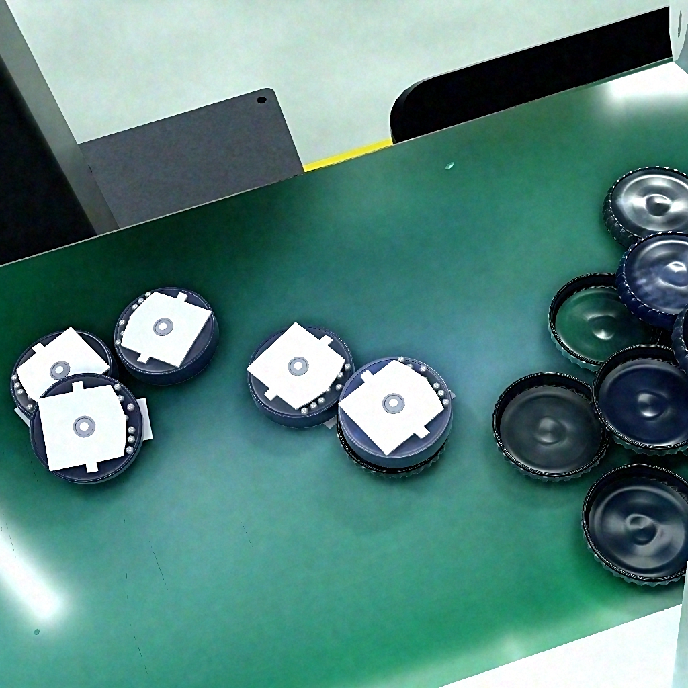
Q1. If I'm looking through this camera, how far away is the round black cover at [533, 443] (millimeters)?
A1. 464 mm

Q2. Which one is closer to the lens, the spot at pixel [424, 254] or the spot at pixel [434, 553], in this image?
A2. The spot at pixel [434, 553]

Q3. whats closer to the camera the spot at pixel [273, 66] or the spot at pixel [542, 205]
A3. The spot at pixel [542, 205]

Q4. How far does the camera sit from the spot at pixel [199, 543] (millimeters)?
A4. 458 mm

